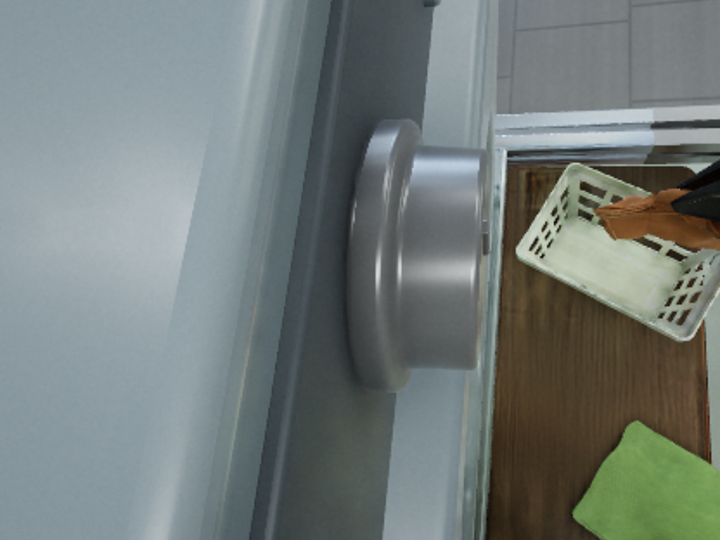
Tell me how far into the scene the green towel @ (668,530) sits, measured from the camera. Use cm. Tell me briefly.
42.1 centimeters.
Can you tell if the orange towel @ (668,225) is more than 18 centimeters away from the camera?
Yes.
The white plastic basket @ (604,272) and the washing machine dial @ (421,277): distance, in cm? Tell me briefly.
It's about 47.0 centimeters.
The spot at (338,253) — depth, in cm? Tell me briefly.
The depth is 7.1 centimeters.
